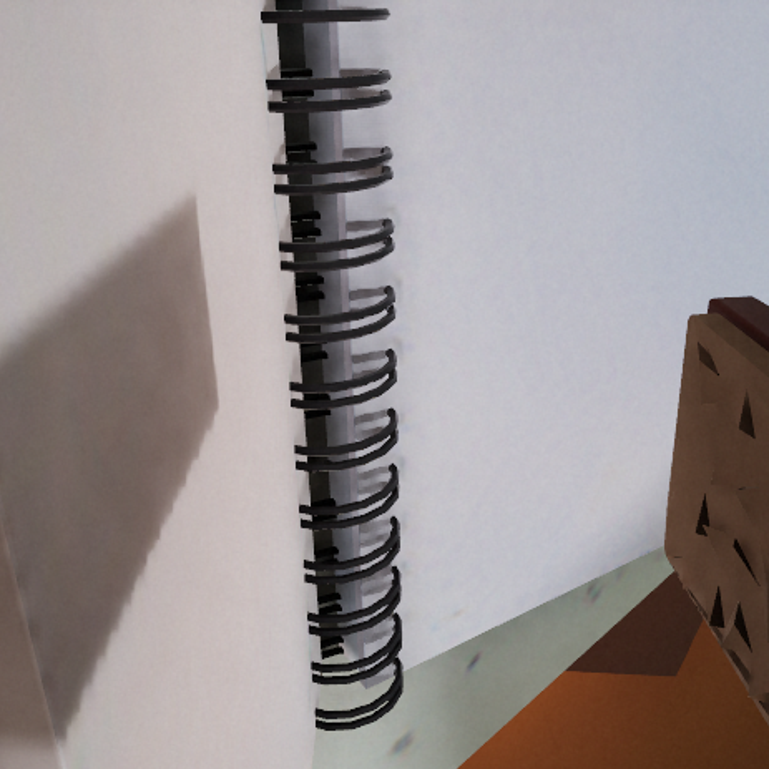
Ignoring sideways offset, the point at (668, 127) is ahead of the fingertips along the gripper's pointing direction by 13.9 centimeters.
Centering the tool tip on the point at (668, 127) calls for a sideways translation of 7.4 centimeters right.
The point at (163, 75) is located 3.9 centimeters from the end effector's fingertips.
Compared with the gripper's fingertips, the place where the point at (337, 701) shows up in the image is lower.
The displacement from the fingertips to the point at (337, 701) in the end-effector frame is 0.5 centimeters left, 13.0 centimeters down and 11.1 centimeters forward.
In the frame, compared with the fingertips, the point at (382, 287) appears higher.
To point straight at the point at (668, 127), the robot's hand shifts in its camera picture up.
